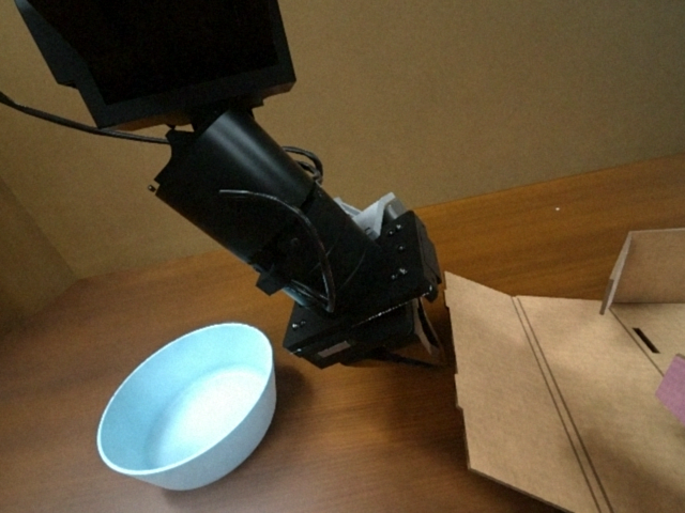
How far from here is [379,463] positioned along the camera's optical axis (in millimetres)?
189

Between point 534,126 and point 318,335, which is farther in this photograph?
point 534,126

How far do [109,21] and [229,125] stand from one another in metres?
0.045

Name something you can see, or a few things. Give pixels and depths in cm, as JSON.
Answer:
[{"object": "light blue bowl", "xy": [204, 405], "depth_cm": 24.5}]

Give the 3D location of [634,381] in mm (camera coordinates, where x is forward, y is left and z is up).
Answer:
(199, -186, -80)

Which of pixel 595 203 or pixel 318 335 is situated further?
pixel 595 203

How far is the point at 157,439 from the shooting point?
224mm

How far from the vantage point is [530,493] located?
139mm

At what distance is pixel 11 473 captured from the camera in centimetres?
22.5

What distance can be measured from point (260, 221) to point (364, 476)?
0.168 metres

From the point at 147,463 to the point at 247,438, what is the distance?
82mm

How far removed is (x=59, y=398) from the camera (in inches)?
11.28

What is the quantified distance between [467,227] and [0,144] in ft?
2.306

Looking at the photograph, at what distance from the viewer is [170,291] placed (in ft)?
1.430

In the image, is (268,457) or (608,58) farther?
(608,58)

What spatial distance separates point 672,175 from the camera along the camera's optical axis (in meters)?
0.457

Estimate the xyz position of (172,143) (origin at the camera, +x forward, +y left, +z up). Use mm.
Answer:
(118, 69, 46)

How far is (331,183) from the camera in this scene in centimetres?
49.9
